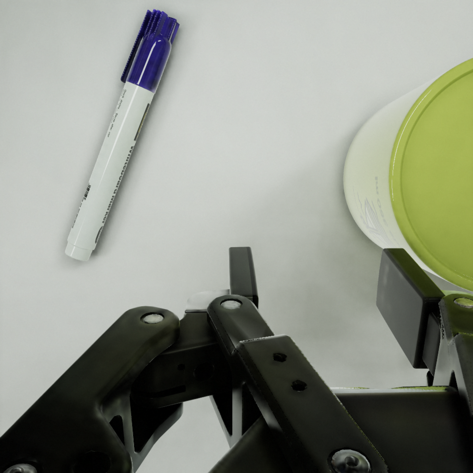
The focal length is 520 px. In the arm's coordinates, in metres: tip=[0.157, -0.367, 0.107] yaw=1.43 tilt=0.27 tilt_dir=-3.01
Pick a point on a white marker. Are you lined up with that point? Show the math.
White marker: pixel (136, 106)
Where the gripper would land: (294, 239)
Gap right in the picture ≈ -0.079 m
Gap up in the picture ≈ 0.068 m
Picture right, in the arm's axes = (cos(yaw), sin(yaw)) = (cos(1.43), sin(1.43)) = (0.140, 0.990)
Picture up, in the arm's axes = (-sin(yaw), cos(yaw)) = (-0.990, 0.140)
Move = gap right · picture right + gap up · picture up = -0.079 · (0.140, 0.990) + 0.068 · (-0.990, 0.140) = (-0.078, -0.069) m
Target = tip + move = (0.157, -0.367) + (-0.078, -0.069) = (0.079, -0.436) m
Length of the move = √((-0.078)² + (-0.069)²) = 0.104 m
Lined up (within 0.02 m)? 0.104 ≥ 0.02, so no
